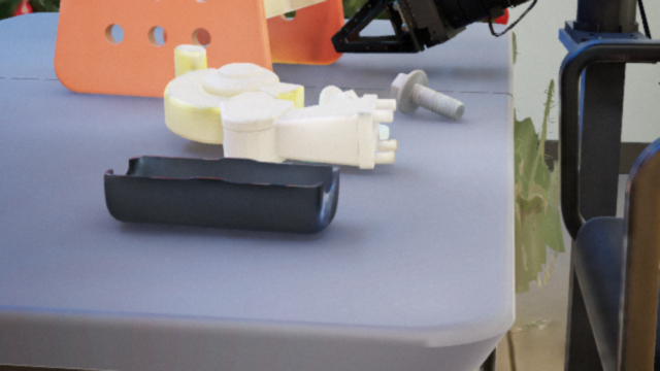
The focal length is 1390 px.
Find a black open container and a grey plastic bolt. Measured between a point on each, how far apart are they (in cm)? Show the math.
Black open container: at (254, 203), depth ≈ 63.5 cm
Grey plastic bolt: at (408, 90), depth ≈ 97.9 cm
Gap across the image ≈ 11.8 cm
Depth gap = 97.9 - 63.5 = 34.4 cm
Straight-line distance = √(gap across the image² + depth gap²) = √(11.8² + 34.4²) = 36.4 cm
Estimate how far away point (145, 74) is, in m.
1.053
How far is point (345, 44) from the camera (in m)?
1.216
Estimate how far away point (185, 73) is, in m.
0.903
